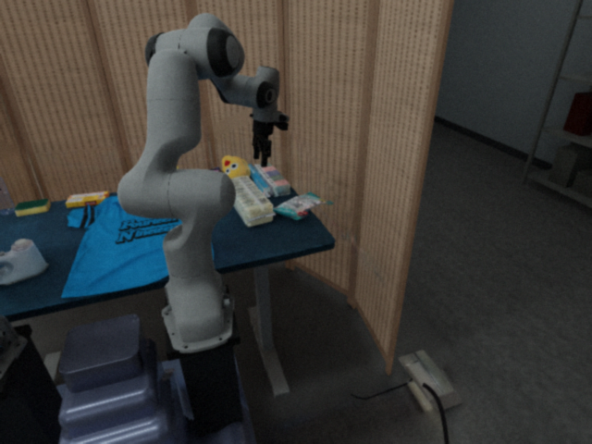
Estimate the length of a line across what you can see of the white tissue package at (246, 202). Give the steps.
Real span: about 12.1 cm
Opposite edges: (236, 209), (262, 192)
Span in pixels = sqrt((262 - 236)^2 + (209 - 192)^2) = 31 px
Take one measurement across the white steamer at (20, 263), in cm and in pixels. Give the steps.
Real span: about 11.2 cm
Opposite edges: (14, 243), (26, 279)
Span in pixels = sqrt((26 - 14)^2 + (279 - 243)^2) = 38 px
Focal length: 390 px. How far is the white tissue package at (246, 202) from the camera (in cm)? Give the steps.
Distance = focal length * real span / span in pixels = 390 * 12.1 / 31 = 152.2 cm
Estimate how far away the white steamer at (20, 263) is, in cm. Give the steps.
Distance = focal length * real span / span in pixels = 390 * 11.2 / 38 = 114.9 cm
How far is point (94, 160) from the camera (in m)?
2.265
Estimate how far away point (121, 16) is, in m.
1.928
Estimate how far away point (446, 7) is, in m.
1.038
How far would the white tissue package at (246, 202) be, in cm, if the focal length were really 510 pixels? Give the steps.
Distance = focal length * real span / span in pixels = 510 * 12.1 / 31 = 199.1 cm
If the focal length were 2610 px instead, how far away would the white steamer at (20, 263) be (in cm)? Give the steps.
Distance = focal length * real span / span in pixels = 2610 * 11.2 / 38 = 769.3 cm
